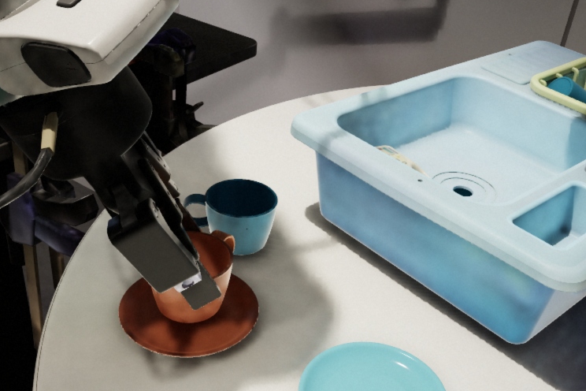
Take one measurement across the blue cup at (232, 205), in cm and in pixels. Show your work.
Actual size ≈ 6.2 cm
Opposite edges: (209, 187), (269, 234)
Size in pixels = √((269 - 209)² + (234 - 187)²) = 76 px
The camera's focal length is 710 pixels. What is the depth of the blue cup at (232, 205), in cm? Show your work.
Depth = focal length · actual size / size in pixels = 710 · 6.2 / 76 = 57.9 cm
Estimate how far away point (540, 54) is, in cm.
76.6
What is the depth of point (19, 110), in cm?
35.8
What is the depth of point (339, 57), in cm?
165.8
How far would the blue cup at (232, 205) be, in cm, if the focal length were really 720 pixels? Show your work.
Depth = focal length · actual size / size in pixels = 720 · 6.2 / 76 = 58.7 cm
